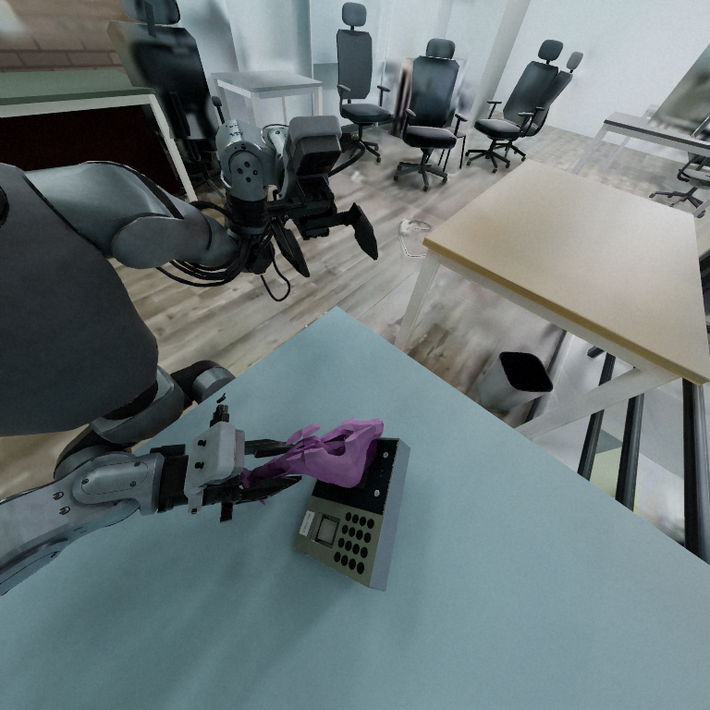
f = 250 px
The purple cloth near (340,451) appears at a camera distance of 0.29 metres.
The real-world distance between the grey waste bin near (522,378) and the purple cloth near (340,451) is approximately 1.36 metres.
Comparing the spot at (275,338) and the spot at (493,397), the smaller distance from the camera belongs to the spot at (493,397).
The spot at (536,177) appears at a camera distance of 1.26 metres.
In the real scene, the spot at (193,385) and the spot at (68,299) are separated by 0.35 metres, point to point.
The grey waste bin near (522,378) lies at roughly 1.31 metres from the camera.
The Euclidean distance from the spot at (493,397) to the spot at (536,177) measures 1.13 metres.
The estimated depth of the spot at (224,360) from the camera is 1.36 metres.
